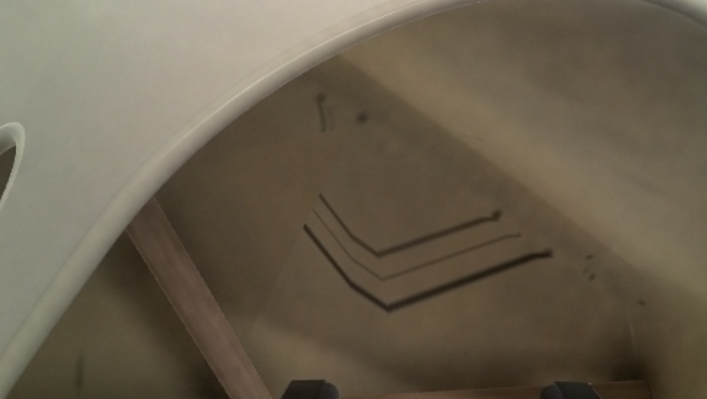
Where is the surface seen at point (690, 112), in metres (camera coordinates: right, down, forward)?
(0.044, -0.011, 0.141)

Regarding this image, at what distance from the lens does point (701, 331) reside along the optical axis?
299 millimetres

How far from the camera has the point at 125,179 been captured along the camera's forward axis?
0.084 metres

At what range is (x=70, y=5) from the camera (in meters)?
0.141

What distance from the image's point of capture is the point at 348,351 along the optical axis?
276 mm

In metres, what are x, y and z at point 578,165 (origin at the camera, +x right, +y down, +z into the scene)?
(0.044, -0.007, 0.213)

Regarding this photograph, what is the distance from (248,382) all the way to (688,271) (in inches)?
4.23

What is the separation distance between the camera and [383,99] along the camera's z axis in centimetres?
25.4

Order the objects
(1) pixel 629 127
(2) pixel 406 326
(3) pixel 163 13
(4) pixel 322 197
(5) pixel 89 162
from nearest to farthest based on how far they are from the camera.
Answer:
(5) pixel 89 162
(3) pixel 163 13
(1) pixel 629 127
(4) pixel 322 197
(2) pixel 406 326

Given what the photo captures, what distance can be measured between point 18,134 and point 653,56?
7.1cm

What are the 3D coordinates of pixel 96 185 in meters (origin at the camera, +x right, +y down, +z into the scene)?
(-0.021, -0.001, 0.089)

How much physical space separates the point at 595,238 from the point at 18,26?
186mm

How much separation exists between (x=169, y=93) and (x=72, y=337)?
0.158 m

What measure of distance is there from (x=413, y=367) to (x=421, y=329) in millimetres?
11

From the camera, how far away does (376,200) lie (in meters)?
0.267

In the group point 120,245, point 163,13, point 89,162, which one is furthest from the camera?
point 120,245

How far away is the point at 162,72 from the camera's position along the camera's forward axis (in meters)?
0.099

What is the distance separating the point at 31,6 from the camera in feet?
0.500

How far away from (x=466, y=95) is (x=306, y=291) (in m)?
0.080

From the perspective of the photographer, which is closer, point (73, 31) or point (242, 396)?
point (73, 31)

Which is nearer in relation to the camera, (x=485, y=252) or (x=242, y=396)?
(x=242, y=396)

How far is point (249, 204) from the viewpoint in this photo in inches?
9.86

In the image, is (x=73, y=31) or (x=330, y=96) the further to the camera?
(x=330, y=96)
